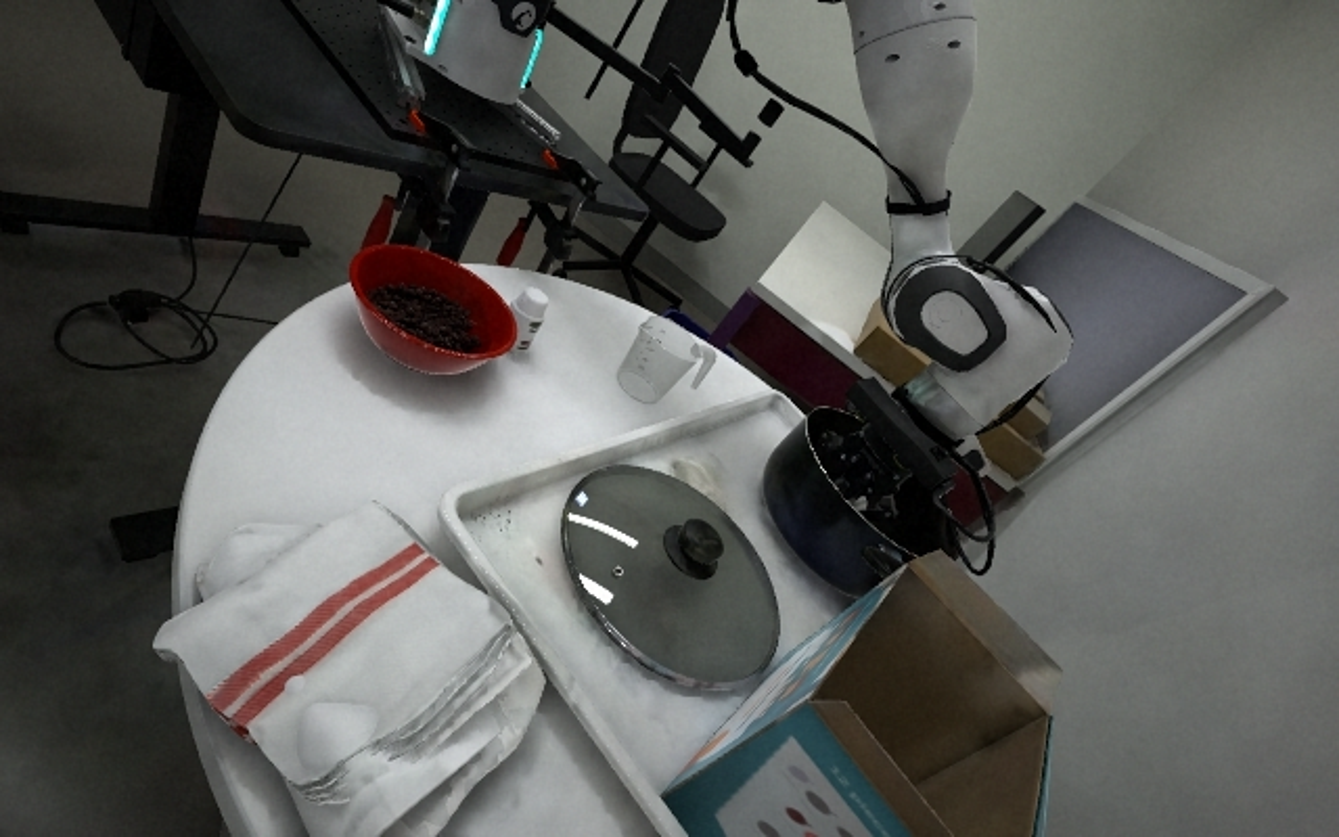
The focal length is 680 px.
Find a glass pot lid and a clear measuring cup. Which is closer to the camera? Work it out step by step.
Glass pot lid: at (706, 589), depth: about 61.7 cm
Clear measuring cup: at (668, 360), depth: about 79.8 cm
Comparison: 61.7 < 79.8
Answer: glass pot lid
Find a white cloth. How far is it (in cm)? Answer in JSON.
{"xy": [375, 789], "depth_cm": 34.3}
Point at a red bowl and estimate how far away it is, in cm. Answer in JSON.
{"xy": [432, 268], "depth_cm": 70.6}
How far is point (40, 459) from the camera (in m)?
1.12
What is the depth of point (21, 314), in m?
1.28
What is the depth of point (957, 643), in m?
0.57
